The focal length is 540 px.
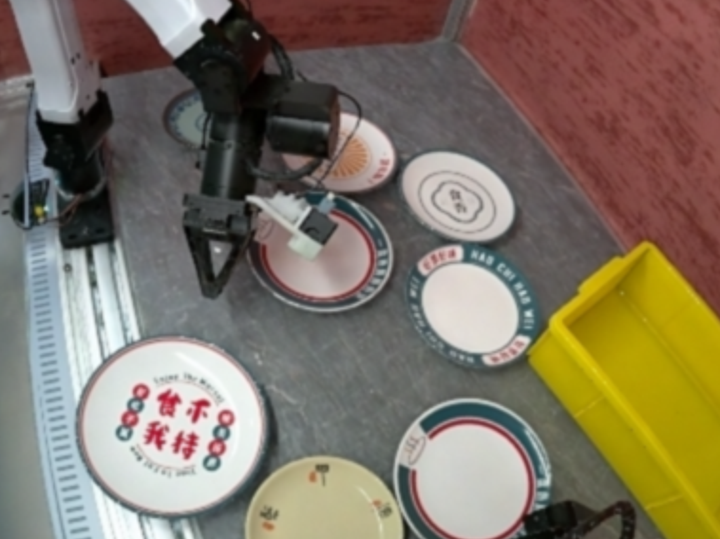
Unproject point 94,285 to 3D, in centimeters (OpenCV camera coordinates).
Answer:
(-31.6, 2.1, 58.9)

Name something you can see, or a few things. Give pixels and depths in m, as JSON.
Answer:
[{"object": "pale yellow plate", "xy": [310, 503], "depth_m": 0.495}, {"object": "yellow plastic bin", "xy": [684, 431], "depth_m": 0.618}, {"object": "white plate", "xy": [204, 431], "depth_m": 0.514}]

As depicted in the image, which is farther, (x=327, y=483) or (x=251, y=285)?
(x=251, y=285)

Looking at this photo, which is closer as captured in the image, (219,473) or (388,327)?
(219,473)

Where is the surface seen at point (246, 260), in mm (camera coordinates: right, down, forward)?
(-139, -10, 647)

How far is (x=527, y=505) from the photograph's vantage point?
528mm

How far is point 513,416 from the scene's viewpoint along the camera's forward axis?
577mm

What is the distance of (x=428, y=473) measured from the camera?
0.535m

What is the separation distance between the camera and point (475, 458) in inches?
21.82

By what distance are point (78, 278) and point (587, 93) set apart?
31.99 inches

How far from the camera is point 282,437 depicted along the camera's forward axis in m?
0.534

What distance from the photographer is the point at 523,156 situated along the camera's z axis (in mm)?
873

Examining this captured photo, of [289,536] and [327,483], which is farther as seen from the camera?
[327,483]

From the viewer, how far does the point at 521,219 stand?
0.784 m

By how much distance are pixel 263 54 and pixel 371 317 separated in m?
0.325

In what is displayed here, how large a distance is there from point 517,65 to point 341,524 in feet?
2.807

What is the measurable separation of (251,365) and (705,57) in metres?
0.704

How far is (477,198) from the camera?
2.564 feet
